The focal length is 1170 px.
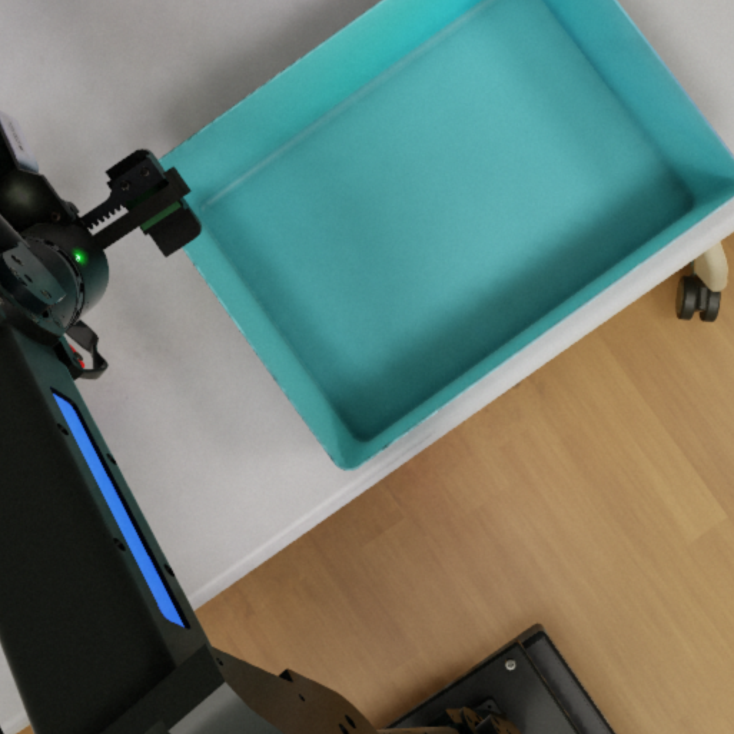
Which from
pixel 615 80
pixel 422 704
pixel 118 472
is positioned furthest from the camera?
pixel 615 80

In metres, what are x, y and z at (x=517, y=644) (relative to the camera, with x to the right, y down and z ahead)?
(0.097, 0.178, 0.758)

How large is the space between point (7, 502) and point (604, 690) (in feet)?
4.26

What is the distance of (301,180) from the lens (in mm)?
889

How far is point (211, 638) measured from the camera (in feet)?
5.32

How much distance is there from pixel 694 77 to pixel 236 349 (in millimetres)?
403

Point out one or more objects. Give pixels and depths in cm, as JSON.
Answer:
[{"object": "turquoise storage box", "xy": [471, 236], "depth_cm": 87.8}]

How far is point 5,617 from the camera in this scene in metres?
0.40

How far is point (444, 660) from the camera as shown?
1.60 m

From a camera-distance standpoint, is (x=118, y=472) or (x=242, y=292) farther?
(x=242, y=292)

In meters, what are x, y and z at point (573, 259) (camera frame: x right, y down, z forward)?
(0.154, -0.080, 0.872)

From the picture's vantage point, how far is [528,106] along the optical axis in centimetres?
87.8

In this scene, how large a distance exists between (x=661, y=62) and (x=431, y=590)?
97.9 cm

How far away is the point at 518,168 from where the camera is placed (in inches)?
34.54

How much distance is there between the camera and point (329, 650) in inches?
63.39

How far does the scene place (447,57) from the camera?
88.4 cm

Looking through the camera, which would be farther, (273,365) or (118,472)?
(273,365)

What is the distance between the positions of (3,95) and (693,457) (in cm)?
104.2
